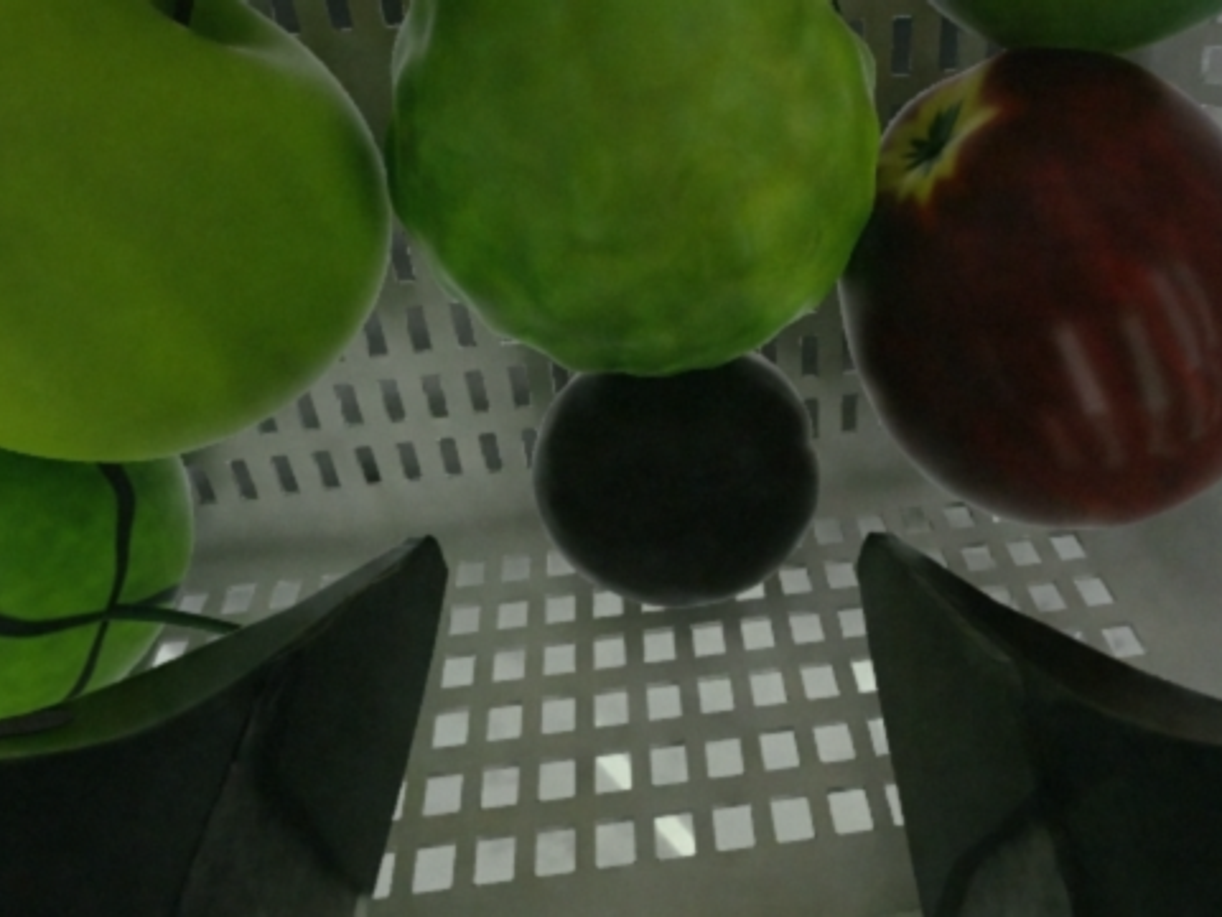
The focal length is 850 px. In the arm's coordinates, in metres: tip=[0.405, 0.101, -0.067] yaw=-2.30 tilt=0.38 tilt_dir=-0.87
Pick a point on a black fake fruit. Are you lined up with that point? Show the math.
Black fake fruit: at (675, 480)
Going straight down, the gripper lands at: (649, 502)
Gap right in the picture ≈ 0.004 m
Gap up in the picture ≈ 0.004 m
Picture right, in the arm's axes = (cos(yaw), sin(yaw)) = (cos(-2.30), sin(-2.30)) = (-0.666, -0.746)
Picture up, in the arm's axes = (-sin(yaw), cos(yaw)) = (0.746, -0.666)
Move = gap right * picture right + gap up * picture up = 0.004 * (-0.666, -0.746) + 0.004 * (0.746, -0.666) = (0.000, -0.006) m
New position = tip + move = (0.405, 0.101) + (0.000, -0.006) = (0.405, 0.095) m
Length of the move = sqrt(0.000^2 + (-0.006)^2) = 0.006 m
Lined up (within 0.02 m)? 0.006 < 0.02, so yes
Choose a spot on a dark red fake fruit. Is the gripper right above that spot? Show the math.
Dark red fake fruit: at (1113, 266)
Going straight down, the gripper lands at: (649, 502)
Gap right in the picture ≈ 0.064 m
Gap up in the picture ≈ 0.048 m
Picture right, in the arm's axes = (cos(yaw), sin(yaw)) = (cos(-2.30), sin(-2.30)) = (-0.666, -0.746)
Picture up, in the arm's axes = (-sin(yaw), cos(yaw)) = (0.746, -0.666)
Move = gap right * picture right + gap up * picture up = 0.064 * (-0.666, -0.746) + 0.048 * (0.746, -0.666) = (-0.007, -0.080) m
New position = tip + move = (0.405, 0.101) + (-0.007, -0.080) = (0.398, 0.021) m
Length of the move = sqrt((-0.007)^2 + (-0.080)^2) = 0.080 m
Lined up (within 0.02 m)? 0.080 >= 0.02, so no
